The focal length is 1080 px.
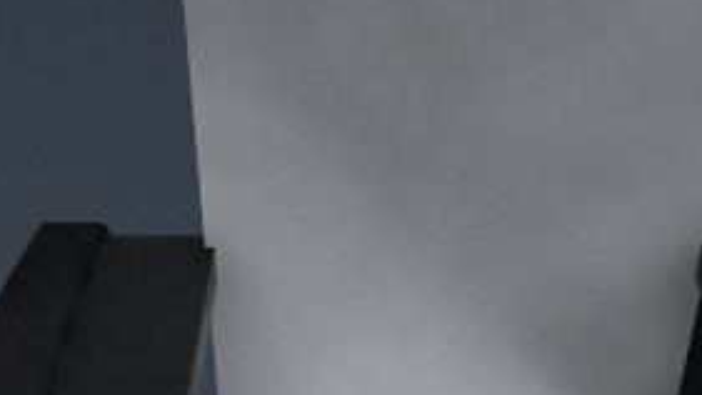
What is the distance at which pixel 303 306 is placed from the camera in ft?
0.24

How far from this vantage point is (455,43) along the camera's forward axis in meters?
0.07

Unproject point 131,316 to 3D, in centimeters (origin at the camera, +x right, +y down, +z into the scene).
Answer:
(-1.3, 0.7, 6.6)

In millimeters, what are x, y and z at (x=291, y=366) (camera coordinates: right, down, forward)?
(-4, 12, 77)

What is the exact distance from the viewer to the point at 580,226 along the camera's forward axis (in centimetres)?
7.2

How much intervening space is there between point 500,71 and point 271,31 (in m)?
0.01

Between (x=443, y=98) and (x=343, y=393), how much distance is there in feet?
0.08

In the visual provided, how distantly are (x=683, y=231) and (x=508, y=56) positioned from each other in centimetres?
1.8

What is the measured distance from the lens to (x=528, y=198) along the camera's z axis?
0.07 m

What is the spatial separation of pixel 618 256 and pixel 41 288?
3.8 cm

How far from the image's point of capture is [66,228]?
7.2cm

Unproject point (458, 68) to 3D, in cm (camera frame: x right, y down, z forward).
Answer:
(0.7, -0.8, 6.6)

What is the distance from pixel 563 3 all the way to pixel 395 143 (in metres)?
0.01

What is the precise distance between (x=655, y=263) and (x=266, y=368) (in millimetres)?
28

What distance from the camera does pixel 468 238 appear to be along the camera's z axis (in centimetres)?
7.2

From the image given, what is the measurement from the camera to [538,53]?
0.07 m

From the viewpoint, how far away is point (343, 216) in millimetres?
71

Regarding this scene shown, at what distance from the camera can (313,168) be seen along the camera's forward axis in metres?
0.07
